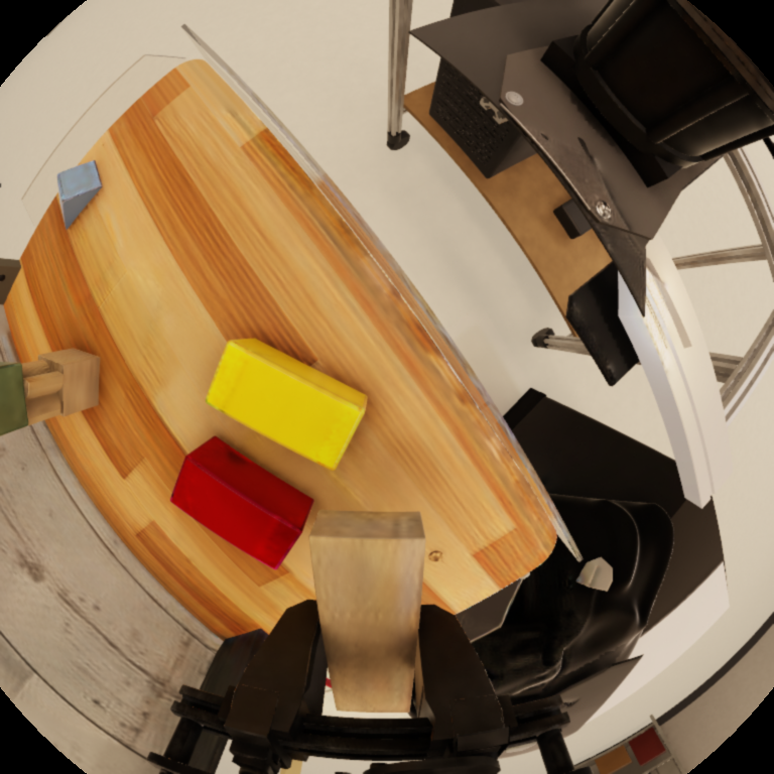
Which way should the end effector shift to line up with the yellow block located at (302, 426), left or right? left
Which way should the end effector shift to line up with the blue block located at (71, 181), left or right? left
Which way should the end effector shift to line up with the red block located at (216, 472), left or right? left
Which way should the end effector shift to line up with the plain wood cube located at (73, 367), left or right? left
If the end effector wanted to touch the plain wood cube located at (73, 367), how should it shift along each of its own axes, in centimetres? left 16.2, up 8.0, forward 4.8
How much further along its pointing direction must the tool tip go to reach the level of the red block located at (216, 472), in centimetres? 4.4
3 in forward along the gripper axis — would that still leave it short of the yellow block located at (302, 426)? No
